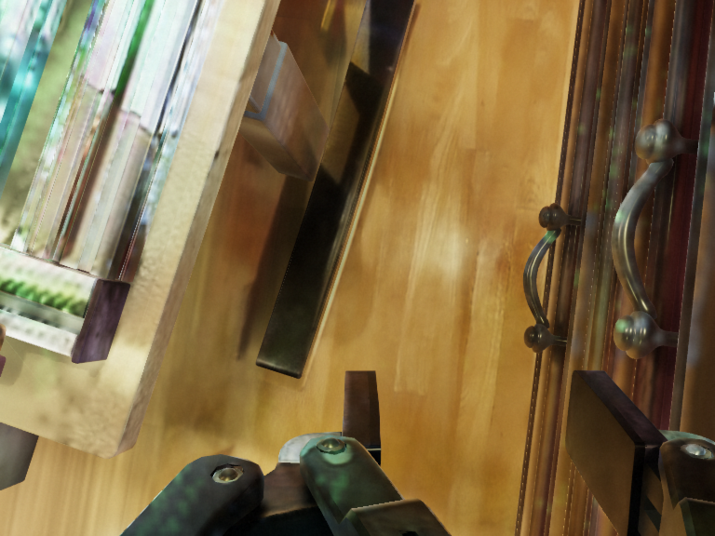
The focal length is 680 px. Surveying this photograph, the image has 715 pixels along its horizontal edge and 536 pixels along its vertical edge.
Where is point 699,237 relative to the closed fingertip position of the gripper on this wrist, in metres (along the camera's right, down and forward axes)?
(0.094, -0.044, 0.075)

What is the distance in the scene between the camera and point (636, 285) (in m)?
0.263

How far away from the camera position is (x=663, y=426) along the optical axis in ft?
0.896

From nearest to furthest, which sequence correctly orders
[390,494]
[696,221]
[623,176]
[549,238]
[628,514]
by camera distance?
[390,494] < [628,514] < [696,221] < [623,176] < [549,238]

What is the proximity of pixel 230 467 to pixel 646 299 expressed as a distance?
0.663ft

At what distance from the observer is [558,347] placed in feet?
1.449

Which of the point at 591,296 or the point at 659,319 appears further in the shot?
the point at 591,296

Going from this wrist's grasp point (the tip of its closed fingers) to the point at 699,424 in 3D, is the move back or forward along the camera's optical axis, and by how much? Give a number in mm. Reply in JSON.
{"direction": "forward", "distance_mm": 51}

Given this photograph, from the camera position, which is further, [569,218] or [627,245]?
[569,218]

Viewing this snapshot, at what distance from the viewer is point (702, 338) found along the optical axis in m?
0.223

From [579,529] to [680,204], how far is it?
0.170 m

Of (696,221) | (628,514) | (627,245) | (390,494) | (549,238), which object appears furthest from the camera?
(549,238)

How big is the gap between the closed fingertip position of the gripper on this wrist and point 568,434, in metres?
0.025

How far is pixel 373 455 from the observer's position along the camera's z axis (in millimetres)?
124

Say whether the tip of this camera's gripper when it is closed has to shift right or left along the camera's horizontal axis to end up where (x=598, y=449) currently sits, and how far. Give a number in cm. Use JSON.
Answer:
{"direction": "right", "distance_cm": 2.4}

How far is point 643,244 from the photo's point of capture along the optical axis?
0.297 m

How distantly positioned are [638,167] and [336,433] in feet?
0.816

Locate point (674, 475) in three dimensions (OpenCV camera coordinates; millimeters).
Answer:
(51, 34, 110)

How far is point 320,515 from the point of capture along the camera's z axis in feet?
0.365

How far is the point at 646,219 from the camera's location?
0.298 meters

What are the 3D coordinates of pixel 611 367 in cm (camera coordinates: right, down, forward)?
(12.0, 4.7, 32.2)

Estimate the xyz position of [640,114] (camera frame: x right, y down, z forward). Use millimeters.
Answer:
(138, -75, 332)

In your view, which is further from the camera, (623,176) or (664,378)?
(623,176)

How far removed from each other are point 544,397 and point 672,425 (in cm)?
21.7

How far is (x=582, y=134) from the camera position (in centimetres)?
45.5

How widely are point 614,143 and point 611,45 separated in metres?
0.076

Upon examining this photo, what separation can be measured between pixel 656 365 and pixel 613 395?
0.491 ft
